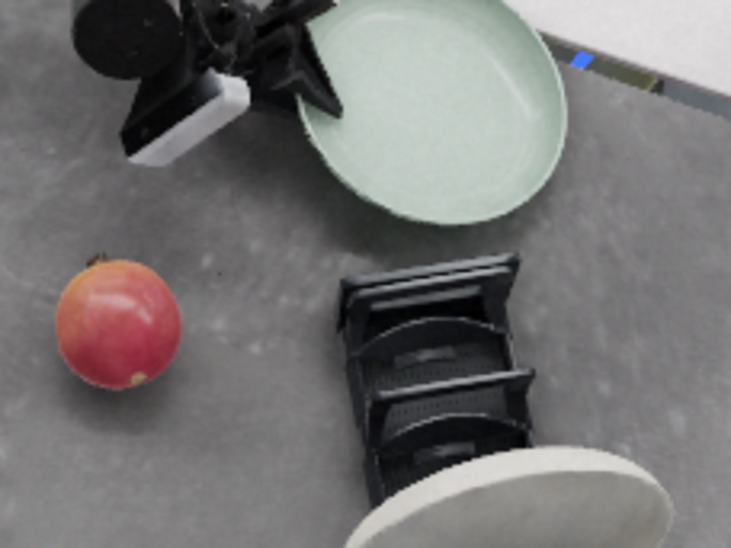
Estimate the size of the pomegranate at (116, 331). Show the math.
Real size ~ 7.8 cm
Endpoints: (101, 387), (135, 263)
Size in the image = sqrt((135 - 101)**2 + (387 - 263)**2) = 129 px
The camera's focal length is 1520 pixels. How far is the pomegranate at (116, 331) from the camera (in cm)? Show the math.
Depth = focal length * real size / size in the image = 1520 * 7.8 / 129 = 91.9 cm
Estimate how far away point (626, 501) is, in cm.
88.6
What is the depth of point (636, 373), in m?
1.012
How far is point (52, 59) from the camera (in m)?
1.049
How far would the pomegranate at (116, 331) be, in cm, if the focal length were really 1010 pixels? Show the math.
Depth = focal length * real size / size in the image = 1010 * 7.8 / 129 = 61.1 cm
